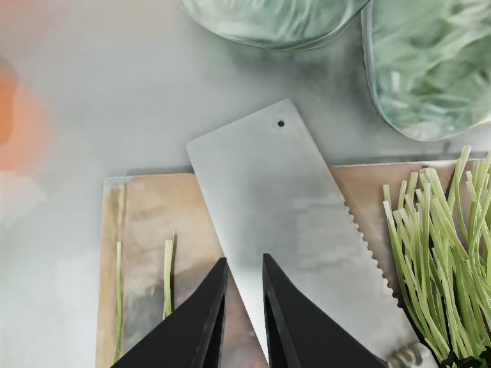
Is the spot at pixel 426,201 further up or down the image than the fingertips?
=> up
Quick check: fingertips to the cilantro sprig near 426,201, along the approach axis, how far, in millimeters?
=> 62
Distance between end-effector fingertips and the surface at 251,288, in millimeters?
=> 67
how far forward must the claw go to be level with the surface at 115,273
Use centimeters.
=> 4.8
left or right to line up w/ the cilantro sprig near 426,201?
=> right
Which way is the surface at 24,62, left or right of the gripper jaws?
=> left
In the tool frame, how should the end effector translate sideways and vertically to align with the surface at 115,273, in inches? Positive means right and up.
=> (-3.8, -2.0)
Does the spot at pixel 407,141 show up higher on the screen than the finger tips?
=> yes
